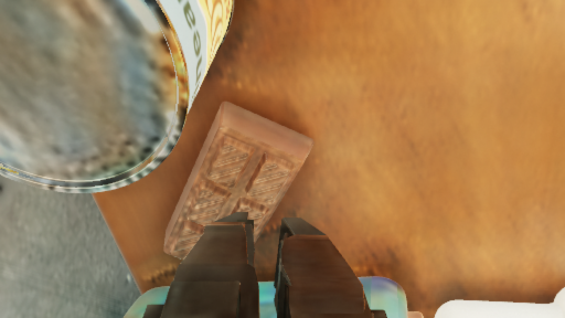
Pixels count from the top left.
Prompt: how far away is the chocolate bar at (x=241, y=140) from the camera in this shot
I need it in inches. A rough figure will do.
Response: Approx. 6 in.

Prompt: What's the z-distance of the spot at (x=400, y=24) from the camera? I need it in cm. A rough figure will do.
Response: Approx. 15 cm.

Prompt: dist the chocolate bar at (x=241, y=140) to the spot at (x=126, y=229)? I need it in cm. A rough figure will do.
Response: Approx. 7 cm.

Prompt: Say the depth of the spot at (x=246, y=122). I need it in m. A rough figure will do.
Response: Approx. 0.17 m.

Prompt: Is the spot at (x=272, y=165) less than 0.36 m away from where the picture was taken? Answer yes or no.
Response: Yes.

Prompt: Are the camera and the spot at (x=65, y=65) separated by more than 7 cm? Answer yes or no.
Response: Yes.

